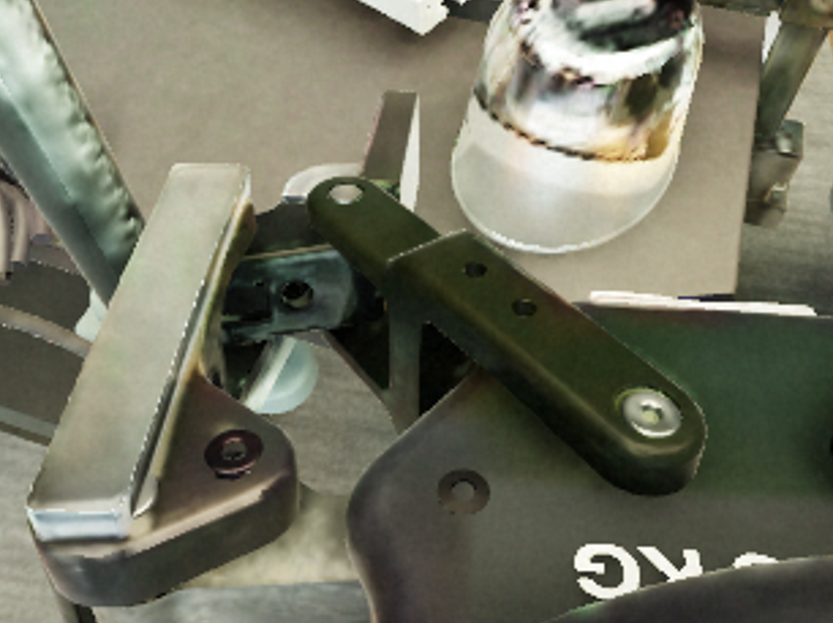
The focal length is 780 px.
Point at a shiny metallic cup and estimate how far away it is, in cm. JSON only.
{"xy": [622, 74], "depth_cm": 20.5}
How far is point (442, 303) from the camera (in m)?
0.091
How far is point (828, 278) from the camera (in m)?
1.227
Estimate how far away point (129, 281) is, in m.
0.091
